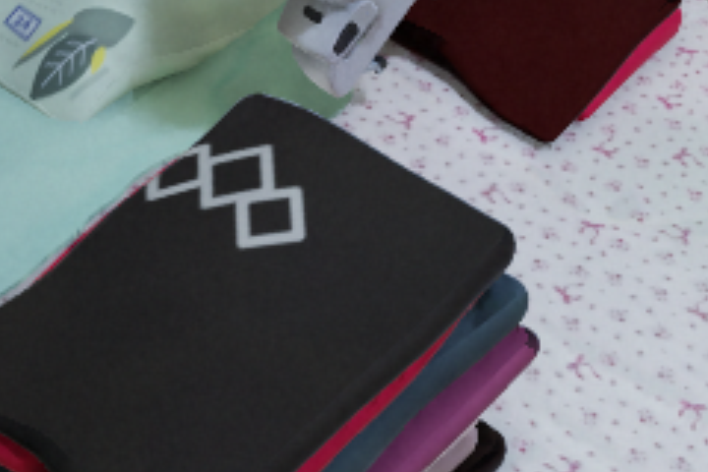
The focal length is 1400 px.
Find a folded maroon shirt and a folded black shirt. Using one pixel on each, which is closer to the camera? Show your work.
Folded maroon shirt: pixel (523, 39), depth: about 141.2 cm
Folded black shirt: pixel (190, 287), depth: about 91.4 cm
Depths: 91.4 < 141.2
Answer: folded black shirt
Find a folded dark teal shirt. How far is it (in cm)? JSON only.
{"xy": [464, 346], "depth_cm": 93.3}
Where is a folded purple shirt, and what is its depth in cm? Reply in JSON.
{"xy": [441, 417], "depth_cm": 93.5}
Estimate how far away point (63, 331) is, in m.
0.899
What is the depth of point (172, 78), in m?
1.405
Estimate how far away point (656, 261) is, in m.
1.270
